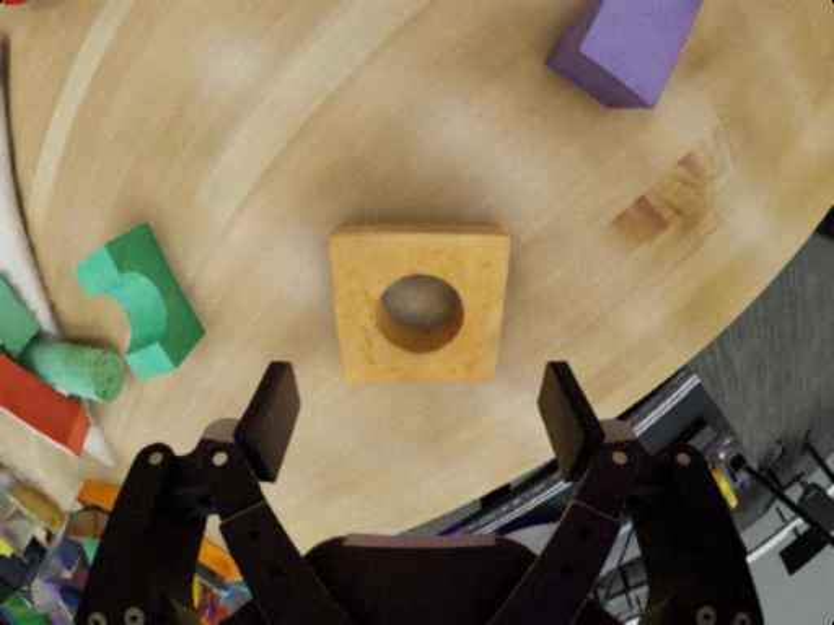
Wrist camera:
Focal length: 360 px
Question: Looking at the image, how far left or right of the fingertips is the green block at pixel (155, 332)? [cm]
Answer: left 14

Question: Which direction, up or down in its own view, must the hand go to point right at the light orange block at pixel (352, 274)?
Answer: up

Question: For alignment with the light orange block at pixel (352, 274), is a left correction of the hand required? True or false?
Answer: True.

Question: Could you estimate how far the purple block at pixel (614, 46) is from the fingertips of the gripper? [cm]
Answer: 14

